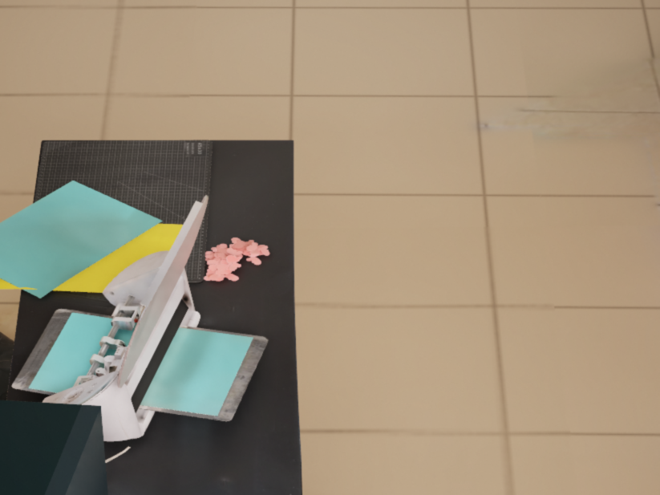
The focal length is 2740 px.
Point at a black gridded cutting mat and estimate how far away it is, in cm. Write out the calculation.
Position in the image: (108, 172)
Endpoints: (37, 182), (210, 182)
Size in the image = 210 - 37 = 173 px
Physical size ~ 29.8 cm
Distance from the camera = focal length * physical size / size in the image = 2740 * 29.8 / 173 = 472.0 cm
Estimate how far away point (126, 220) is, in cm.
461.2
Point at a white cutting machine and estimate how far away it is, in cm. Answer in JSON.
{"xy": [149, 300], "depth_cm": 399.3}
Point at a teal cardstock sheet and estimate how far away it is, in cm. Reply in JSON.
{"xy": [26, 245], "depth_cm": 455.3}
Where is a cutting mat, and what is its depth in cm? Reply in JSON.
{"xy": [217, 359], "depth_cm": 422.1}
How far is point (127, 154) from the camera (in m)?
4.79
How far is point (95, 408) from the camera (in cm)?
381.0
